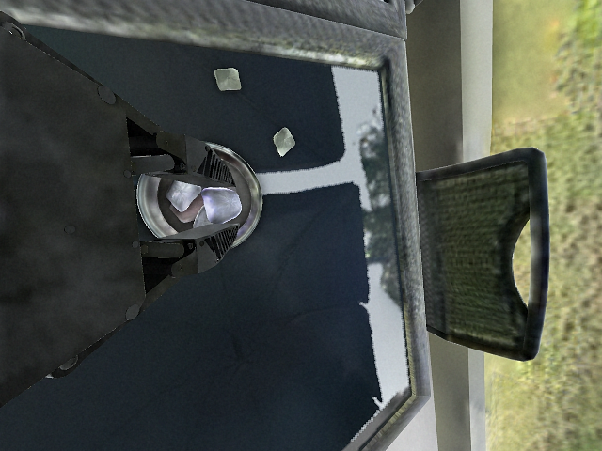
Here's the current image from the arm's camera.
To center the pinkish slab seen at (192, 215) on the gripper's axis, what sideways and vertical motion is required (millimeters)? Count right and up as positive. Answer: [-47, -11]
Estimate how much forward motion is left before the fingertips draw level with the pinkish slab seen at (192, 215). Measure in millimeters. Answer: 20
